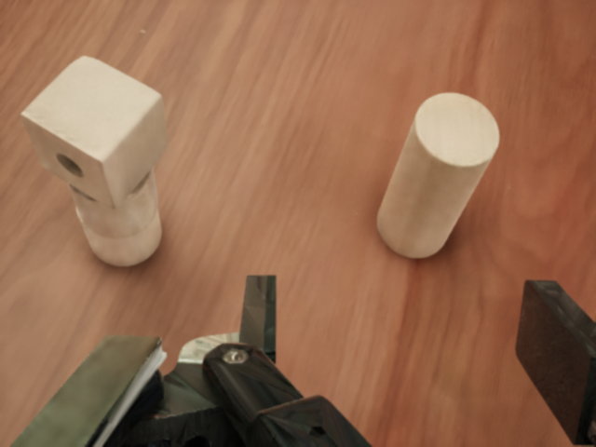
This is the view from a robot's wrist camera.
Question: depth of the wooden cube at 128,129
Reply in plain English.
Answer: Somewhere near 19.0 centimeters.

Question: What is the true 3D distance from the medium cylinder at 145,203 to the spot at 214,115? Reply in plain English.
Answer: approx 8.7 centimeters

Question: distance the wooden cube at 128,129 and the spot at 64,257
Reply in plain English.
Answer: That's roughly 9.7 centimeters.

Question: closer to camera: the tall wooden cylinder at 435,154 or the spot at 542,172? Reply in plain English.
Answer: The closer one is the tall wooden cylinder at 435,154.

